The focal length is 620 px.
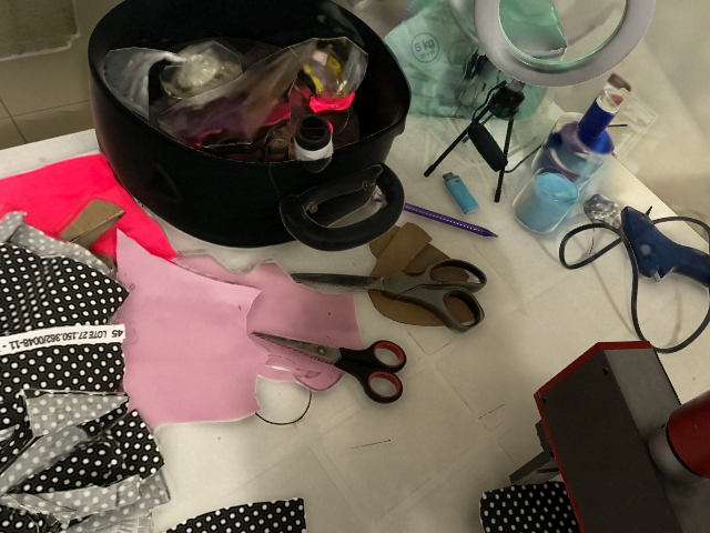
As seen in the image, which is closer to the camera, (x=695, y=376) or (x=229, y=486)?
(x=229, y=486)

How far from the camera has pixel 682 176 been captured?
86.0 cm

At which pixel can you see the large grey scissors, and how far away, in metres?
[418,294], 0.612 metres

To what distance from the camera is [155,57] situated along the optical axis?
0.614 m

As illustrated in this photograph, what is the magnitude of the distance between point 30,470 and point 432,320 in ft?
1.200

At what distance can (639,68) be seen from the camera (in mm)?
853

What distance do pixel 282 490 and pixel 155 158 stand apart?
301 mm

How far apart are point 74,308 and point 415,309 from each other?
0.311 meters

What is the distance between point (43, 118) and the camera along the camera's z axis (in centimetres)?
155.8

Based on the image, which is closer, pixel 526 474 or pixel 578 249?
pixel 526 474

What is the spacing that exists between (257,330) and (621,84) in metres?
0.654

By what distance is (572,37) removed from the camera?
0.912 metres

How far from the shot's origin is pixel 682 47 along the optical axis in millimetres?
801

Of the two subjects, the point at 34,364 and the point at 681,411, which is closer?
the point at 681,411

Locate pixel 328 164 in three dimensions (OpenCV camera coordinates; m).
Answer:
(-0.025, -0.095, 0.576)

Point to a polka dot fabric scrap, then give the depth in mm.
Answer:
(62, 420), 430 mm

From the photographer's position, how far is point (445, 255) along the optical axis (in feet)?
2.195

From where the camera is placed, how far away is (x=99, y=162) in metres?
0.601

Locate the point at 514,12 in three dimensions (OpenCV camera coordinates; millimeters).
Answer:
(218, -347, 843)
